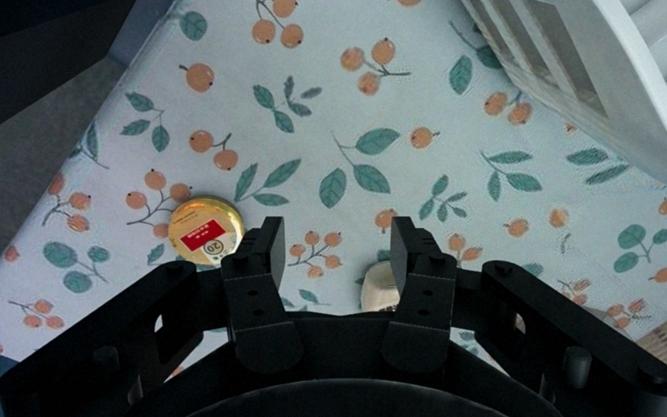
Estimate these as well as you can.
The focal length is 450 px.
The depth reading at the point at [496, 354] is 5.1 in.
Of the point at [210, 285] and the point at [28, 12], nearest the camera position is the point at [210, 285].
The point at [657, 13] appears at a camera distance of 8.3 in.
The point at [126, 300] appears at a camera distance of 4.6 in.
